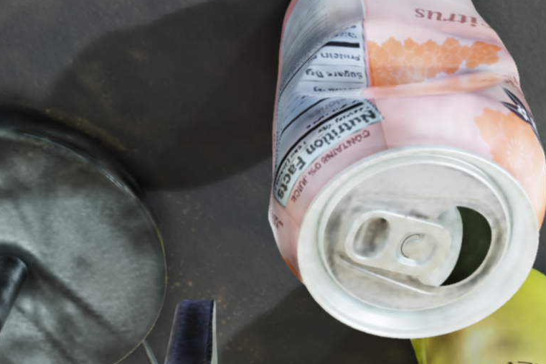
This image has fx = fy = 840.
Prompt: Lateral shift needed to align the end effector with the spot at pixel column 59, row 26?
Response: Left: 0.105m.

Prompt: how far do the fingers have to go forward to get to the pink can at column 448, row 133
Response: 0.023m.

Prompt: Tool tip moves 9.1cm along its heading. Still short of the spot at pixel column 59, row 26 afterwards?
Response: Yes.

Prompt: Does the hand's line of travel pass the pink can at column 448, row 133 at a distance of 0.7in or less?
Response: No.

